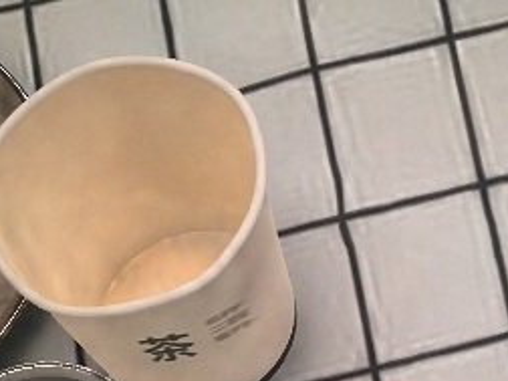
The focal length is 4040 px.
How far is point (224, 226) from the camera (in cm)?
106.5
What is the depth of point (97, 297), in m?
1.062
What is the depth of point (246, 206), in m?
1.047
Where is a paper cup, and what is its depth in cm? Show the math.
Location: (93, 174)
Edges: (62, 325), (260, 128)
Span in pixels = sqrt((260 - 62)^2 + (325 - 128)^2) = 279 px
Actual span: about 6.8 cm
Distance from the camera = focal length * actual span / span in pixels = 4040 * 6.8 / 279 = 98.5 cm
